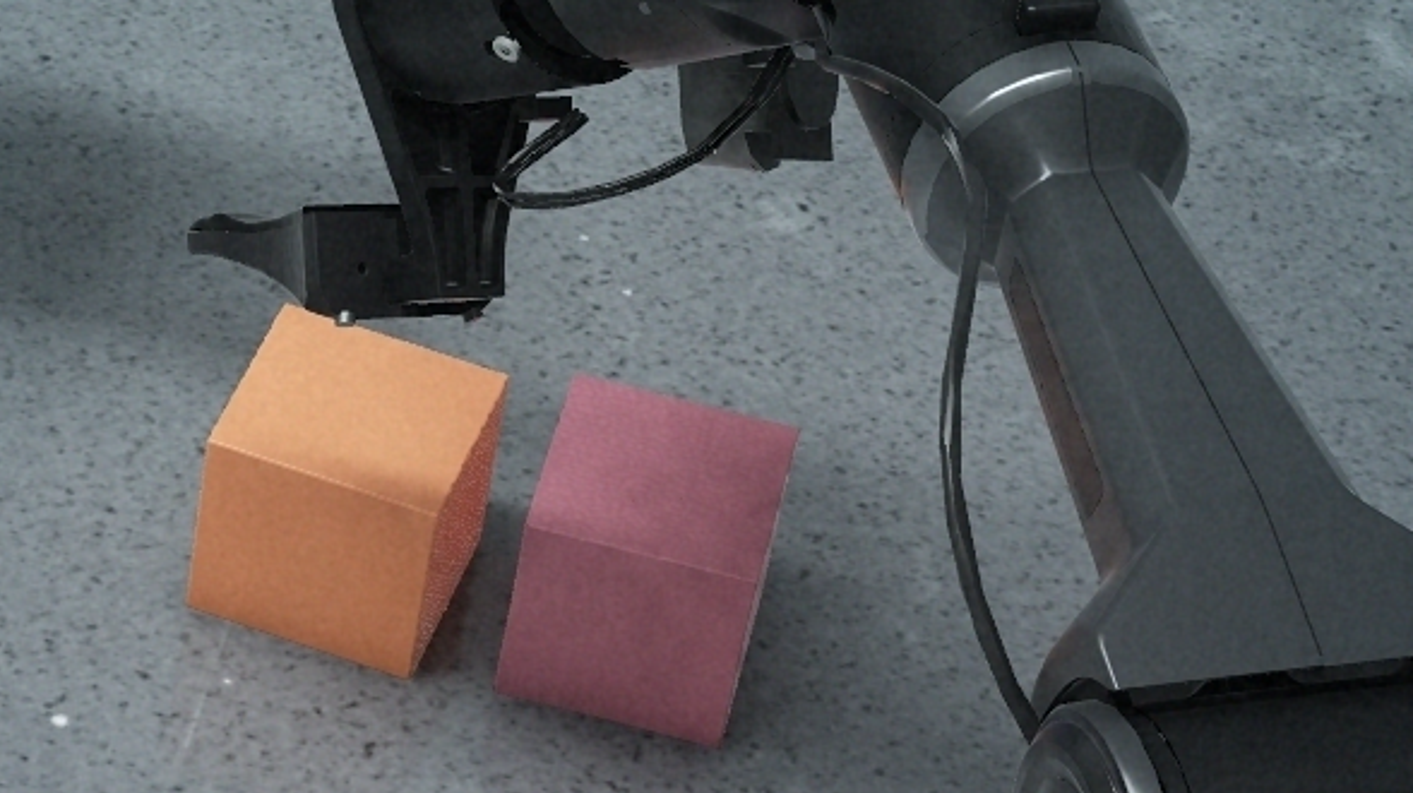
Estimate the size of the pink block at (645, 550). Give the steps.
Real size ≈ 8.5 cm
Edges: (603, 718), (683, 399)
Apparent size = √((683 - 603)² + (718 - 399)²) = 329 px
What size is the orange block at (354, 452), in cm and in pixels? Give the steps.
Real size ≈ 8.2 cm
Edges: (294, 641), (392, 338)
Apparent size = √((392 - 294)² + (641 - 338)²) = 318 px
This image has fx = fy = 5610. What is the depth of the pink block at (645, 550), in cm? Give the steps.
Distance from the camera = focal length · real size / apparent size = 5610 · 8.5 / 329 = 144.9 cm
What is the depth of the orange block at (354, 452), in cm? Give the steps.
Distance from the camera = focal length · real size / apparent size = 5610 · 8.2 / 318 = 144.7 cm
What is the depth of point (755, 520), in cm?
142.0
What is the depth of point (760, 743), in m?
1.450
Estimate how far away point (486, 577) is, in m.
1.480
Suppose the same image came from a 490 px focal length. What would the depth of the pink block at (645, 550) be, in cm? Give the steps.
Distance from the camera = focal length · real size / apparent size = 490 · 8.5 / 329 = 12.7 cm
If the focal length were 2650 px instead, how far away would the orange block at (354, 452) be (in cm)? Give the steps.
Distance from the camera = focal length · real size / apparent size = 2650 · 8.2 / 318 = 68.3 cm
